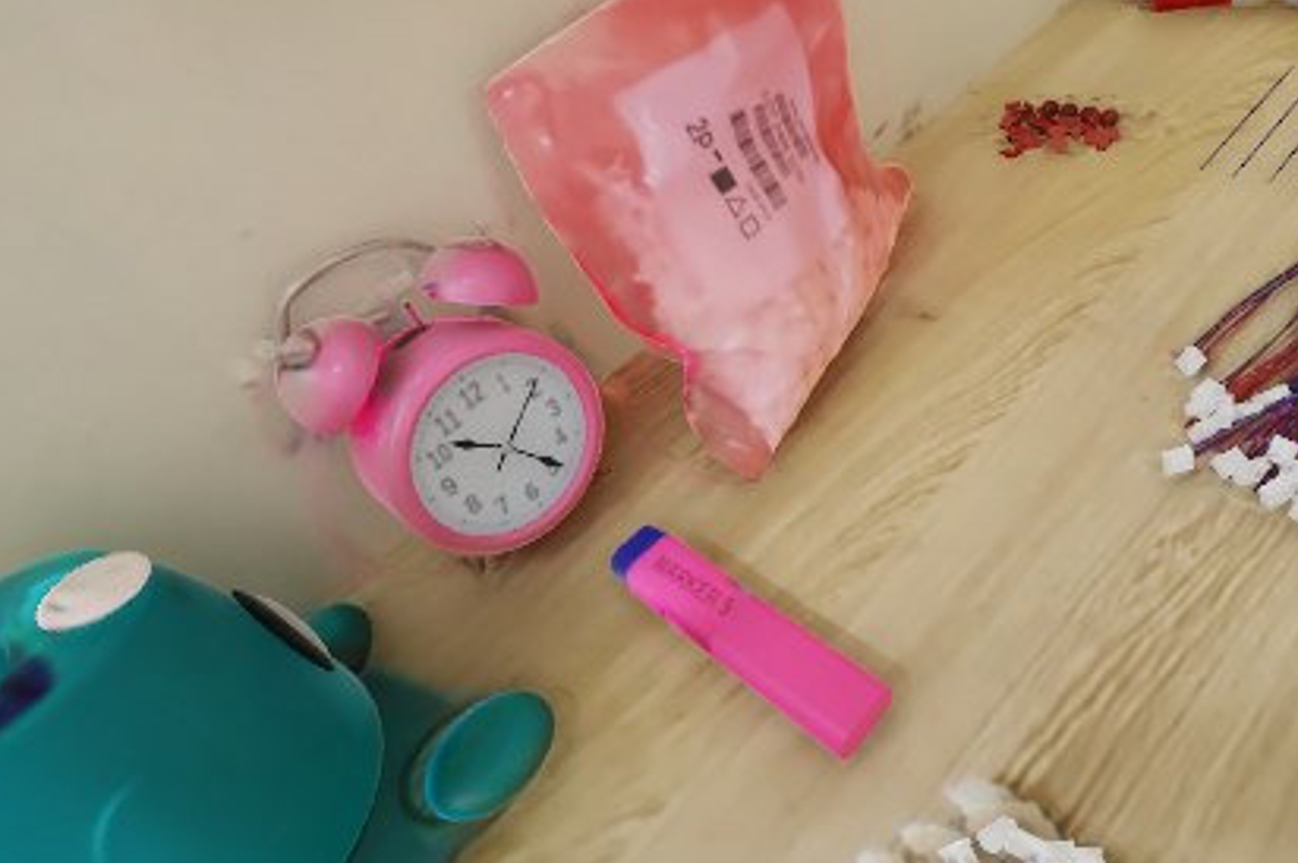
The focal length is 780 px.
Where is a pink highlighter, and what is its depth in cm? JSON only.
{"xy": [820, 707], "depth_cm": 23.1}
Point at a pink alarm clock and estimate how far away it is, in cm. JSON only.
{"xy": [505, 420], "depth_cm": 28.0}
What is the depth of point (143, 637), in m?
0.193
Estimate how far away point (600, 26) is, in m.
0.283
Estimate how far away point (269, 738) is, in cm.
21.4
